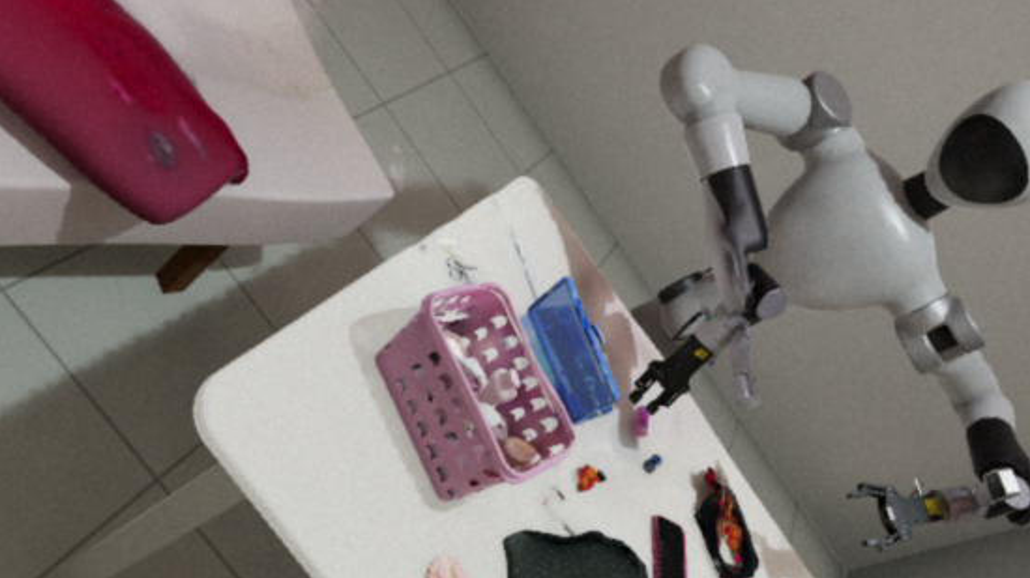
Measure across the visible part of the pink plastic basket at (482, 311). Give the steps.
True span ≈ 25.0 cm
Edges: (428, 295), (515, 484)
Span in pixels = √((515 - 428)² + (484 - 295)²) = 208 px
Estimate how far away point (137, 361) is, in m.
1.66
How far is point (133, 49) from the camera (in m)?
1.21
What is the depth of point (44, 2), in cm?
114.5
